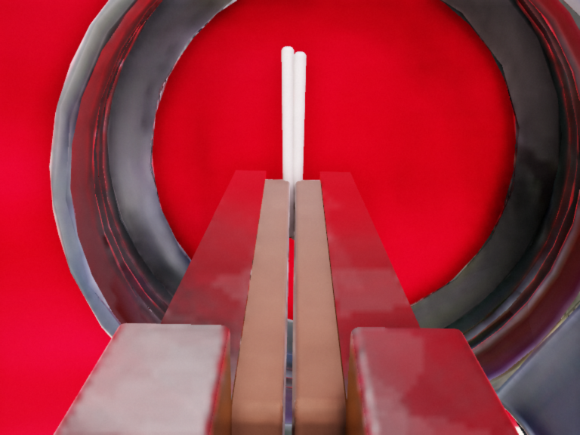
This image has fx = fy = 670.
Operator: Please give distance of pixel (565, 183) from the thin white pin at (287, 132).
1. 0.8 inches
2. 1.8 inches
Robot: 2
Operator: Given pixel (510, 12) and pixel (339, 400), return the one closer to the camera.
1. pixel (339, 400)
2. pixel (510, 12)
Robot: 1
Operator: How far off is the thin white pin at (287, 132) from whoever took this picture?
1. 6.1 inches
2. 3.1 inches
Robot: 2
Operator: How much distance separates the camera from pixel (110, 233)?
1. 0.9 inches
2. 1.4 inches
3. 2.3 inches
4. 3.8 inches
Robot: 4
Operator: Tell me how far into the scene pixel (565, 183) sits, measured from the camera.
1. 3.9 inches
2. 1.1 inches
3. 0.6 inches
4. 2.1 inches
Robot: 1
